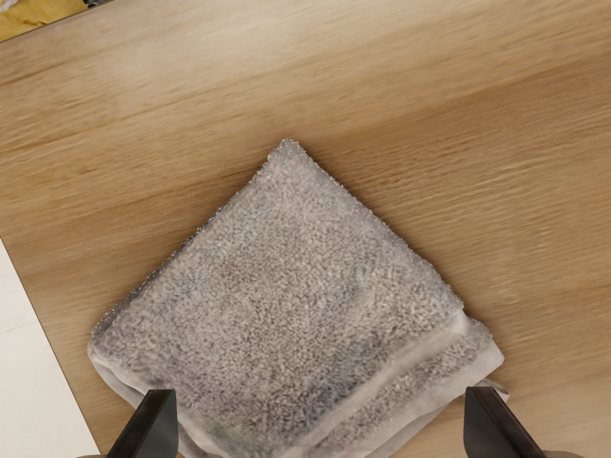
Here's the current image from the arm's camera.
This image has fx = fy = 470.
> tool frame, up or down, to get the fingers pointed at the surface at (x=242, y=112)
up
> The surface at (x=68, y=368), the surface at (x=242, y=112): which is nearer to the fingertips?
surface at (x=242, y=112)
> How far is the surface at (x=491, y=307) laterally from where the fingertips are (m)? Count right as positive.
0.107
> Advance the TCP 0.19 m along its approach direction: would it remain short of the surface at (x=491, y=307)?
Nope
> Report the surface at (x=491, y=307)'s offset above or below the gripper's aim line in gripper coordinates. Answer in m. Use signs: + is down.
0.017
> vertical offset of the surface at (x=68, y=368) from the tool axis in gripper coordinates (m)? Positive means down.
0.064
